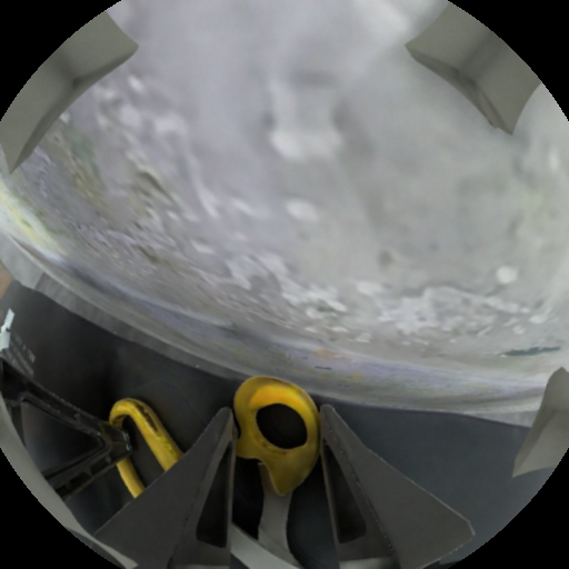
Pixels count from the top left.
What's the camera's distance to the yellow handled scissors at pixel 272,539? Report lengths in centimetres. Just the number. 5.6
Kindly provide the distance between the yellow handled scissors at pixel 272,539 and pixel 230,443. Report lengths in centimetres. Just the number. 5.9
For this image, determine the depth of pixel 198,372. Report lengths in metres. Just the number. 0.104
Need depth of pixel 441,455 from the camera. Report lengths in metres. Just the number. 0.075
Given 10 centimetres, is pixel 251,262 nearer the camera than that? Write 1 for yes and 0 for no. 1
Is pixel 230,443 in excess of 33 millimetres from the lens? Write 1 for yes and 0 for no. 1
